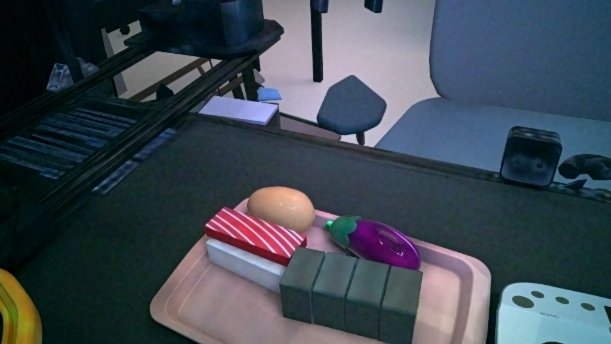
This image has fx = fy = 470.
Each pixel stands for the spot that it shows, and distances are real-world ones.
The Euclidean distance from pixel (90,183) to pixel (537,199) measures 43 centimetres.
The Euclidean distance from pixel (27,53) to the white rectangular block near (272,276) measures 49 centimetres.
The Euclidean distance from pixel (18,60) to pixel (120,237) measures 35 centimetres.
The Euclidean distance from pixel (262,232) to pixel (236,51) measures 40 centimetres.
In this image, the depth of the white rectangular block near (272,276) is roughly 34 centimetres.
